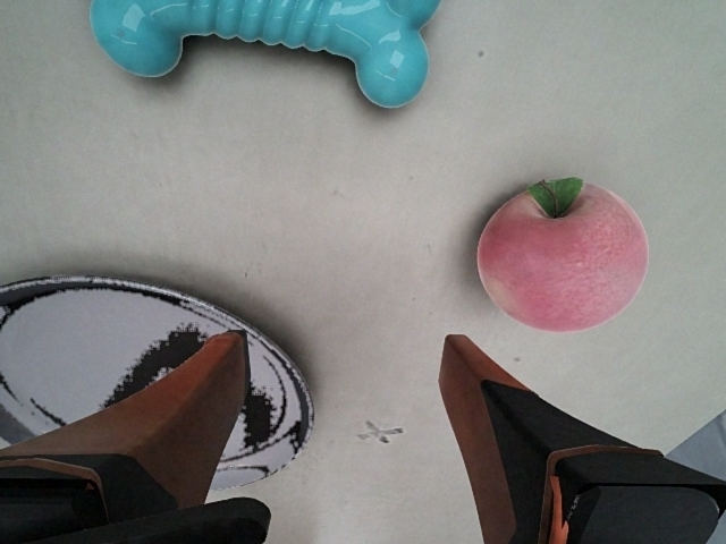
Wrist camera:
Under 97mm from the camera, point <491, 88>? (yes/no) no
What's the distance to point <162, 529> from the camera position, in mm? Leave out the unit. 40
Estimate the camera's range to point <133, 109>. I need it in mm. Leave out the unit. 167
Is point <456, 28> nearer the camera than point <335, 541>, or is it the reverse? point <456, 28>
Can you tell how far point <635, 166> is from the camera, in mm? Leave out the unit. 192
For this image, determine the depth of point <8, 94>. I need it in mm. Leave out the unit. 162
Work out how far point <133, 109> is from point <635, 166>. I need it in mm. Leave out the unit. 264
